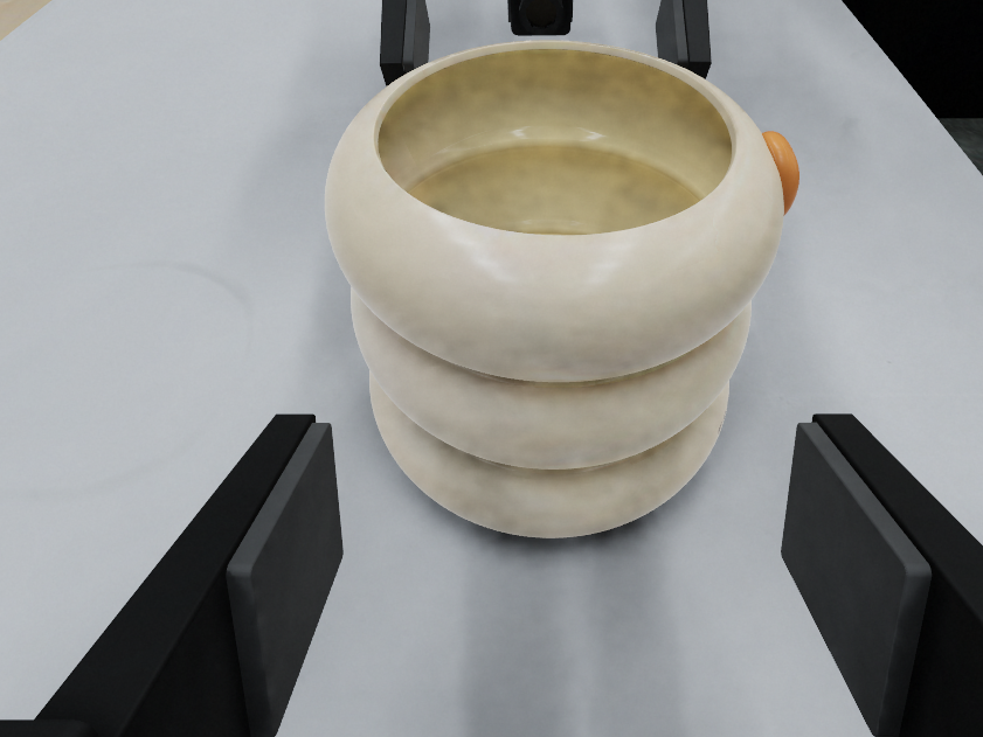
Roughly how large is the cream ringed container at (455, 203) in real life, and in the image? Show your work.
Actual span ~ 12.7 cm
Edges: (455, 513), (606, 44)
Span in pixels = sqrt((606 - 455)**2 + (513 - 44)**2) = 493 px
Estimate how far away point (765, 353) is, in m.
0.235
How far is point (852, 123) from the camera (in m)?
0.336
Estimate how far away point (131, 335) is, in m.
0.241
